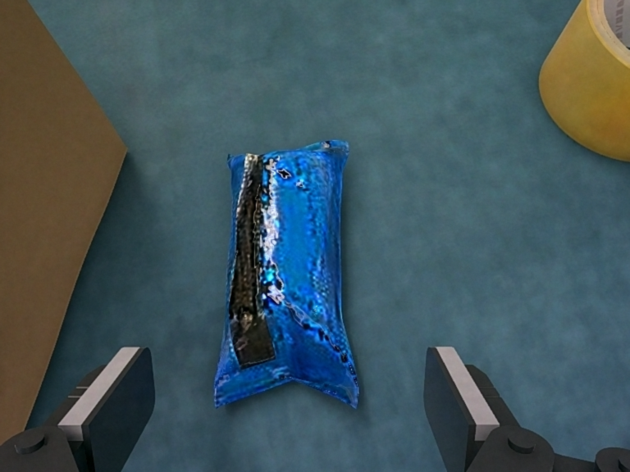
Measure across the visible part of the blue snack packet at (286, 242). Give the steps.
Real size ≈ 10.0 cm
Edge pixels: (286, 150), (286, 381)
Apparent size = 381 - 150 = 231 px
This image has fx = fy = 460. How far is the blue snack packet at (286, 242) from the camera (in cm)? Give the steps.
Distance = focal length · real size / apparent size = 460 · 10.0 / 231 = 19.9 cm
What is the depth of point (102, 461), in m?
0.10
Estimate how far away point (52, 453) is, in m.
0.09
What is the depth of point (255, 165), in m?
0.20
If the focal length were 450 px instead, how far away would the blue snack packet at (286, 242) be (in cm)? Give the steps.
Distance = focal length · real size / apparent size = 450 · 10.0 / 231 = 19.5 cm
